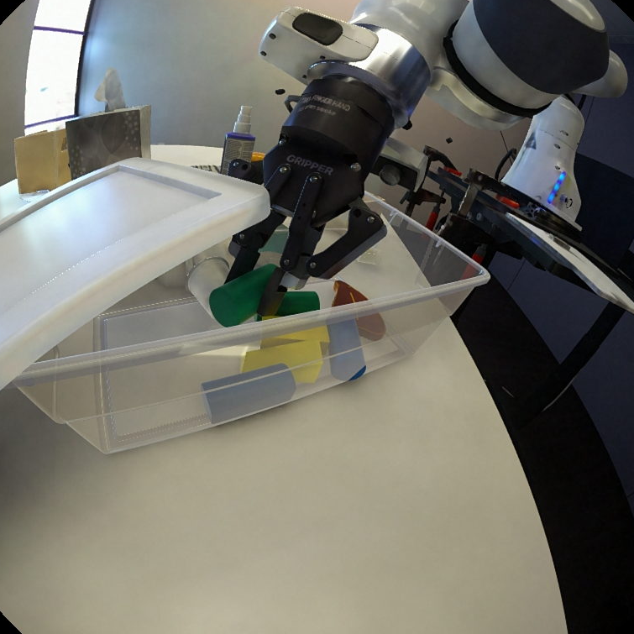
Prompt: Find the depth of the green block at 238,305. Answer in cm.
Response: ~19.2 cm

Prompt: Find the distance between the green block at 238,305 and the white rectangular slab at 584,273. Answer in cm.
Response: ~36.1 cm

Prompt: is the white plastic lid at 60,259 behind the white rectangular slab at 584,273 depth-wise
Write 1 for yes and 0 for no.
Response: 0

Prompt: I'd like the distance from the camera to the surface at 197,486. Answer in cm.
Response: ~15.5 cm

Prompt: Distance of the surface at 530,515 from the lens (cm)?
Response: ~17.0 cm

